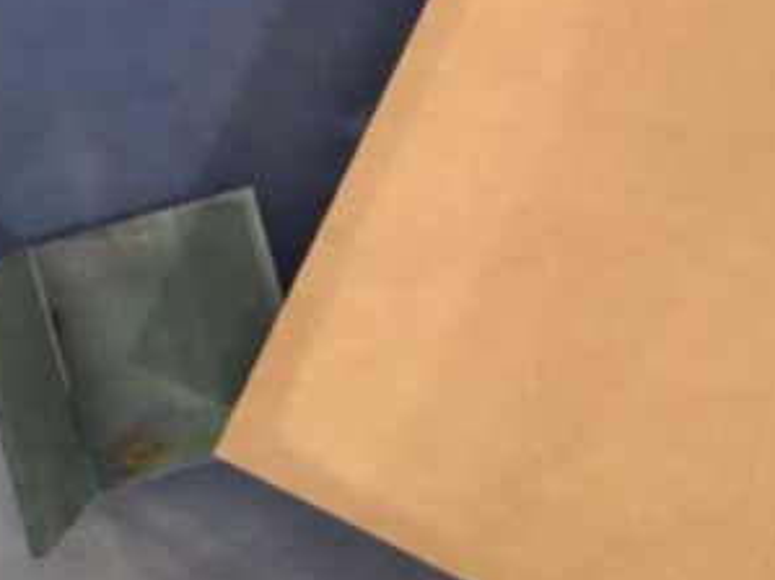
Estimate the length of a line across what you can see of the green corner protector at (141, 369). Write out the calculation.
Physical size ≈ 4.5 cm
Edges: (103, 228), (170, 473)
Apparent size = sqrt((170 - 103)^2 + (473 - 228)^2) = 254 px
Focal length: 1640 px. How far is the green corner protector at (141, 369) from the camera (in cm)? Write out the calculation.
Depth = focal length * physical size / apparent size = 1640 * 4.5 / 254 = 29.1 cm
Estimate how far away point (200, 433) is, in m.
0.29
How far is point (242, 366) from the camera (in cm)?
28.9
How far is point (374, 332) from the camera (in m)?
0.27
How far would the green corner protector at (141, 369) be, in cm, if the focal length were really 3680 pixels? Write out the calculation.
Depth = focal length * physical size / apparent size = 3680 * 4.5 / 254 = 65.2 cm
